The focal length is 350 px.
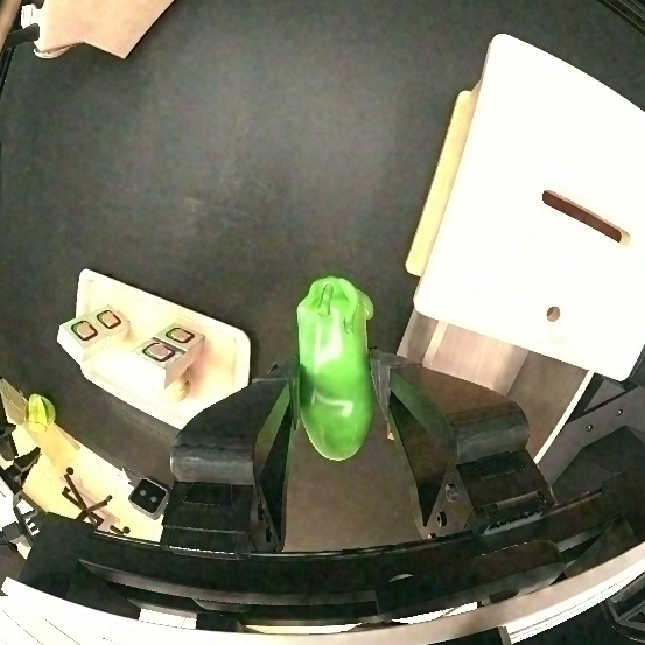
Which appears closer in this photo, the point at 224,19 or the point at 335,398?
the point at 335,398

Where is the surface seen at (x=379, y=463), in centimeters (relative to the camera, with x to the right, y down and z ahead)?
(5.8, 14.6, 33.5)

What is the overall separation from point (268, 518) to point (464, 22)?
328 millimetres

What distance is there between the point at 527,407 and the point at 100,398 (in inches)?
18.82

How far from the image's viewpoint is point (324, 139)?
239 mm

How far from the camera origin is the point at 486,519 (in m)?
0.056

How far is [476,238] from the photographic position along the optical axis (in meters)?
0.145

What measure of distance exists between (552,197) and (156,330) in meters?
0.376

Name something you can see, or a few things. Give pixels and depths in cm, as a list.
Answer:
- small block (167, 366): 25.0 cm
- light green produce (40, 404): 39.3 cm
- wooden box (567, 245): 13.6 cm
- green toy vegetable (325, 349): 13.2 cm

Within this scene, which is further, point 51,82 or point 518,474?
point 51,82

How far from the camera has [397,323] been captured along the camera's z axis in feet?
0.919

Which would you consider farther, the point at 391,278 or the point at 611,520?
the point at 391,278

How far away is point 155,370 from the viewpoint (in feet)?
0.813

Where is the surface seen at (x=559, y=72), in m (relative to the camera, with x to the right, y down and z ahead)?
(0.113, -0.118, 0.107)

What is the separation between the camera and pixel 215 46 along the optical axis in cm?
22.2

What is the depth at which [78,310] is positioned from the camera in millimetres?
327

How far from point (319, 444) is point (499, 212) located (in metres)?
0.129

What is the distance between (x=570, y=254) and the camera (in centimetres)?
13.7
